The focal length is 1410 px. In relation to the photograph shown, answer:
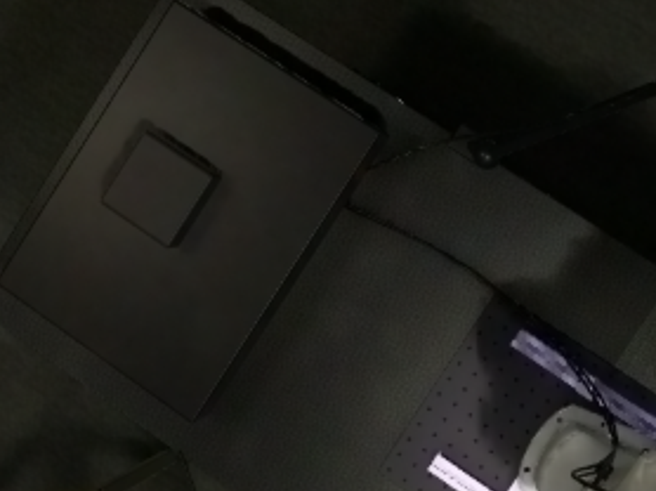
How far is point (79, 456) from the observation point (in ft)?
9.464

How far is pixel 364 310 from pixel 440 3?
0.935 m

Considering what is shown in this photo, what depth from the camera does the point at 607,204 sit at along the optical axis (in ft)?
8.794

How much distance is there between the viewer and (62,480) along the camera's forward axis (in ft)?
9.489

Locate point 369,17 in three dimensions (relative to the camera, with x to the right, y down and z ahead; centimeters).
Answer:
(8.1, -44.7, 275.4)

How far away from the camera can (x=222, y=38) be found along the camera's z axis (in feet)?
6.359

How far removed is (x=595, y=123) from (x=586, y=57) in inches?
5.01

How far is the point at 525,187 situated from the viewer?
6.416ft

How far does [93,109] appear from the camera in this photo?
6.787ft

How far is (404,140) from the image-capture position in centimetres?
198.5

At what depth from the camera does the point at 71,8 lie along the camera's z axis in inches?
112.83

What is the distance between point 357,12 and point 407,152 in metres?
0.871

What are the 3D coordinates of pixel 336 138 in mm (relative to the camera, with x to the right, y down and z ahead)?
(11, -146, 1911)

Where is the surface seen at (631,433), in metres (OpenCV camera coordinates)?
(0.400, 0.247, 1.888)

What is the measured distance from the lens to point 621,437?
189.0 centimetres

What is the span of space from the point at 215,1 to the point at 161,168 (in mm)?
288

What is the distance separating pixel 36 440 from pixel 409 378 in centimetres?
117.4
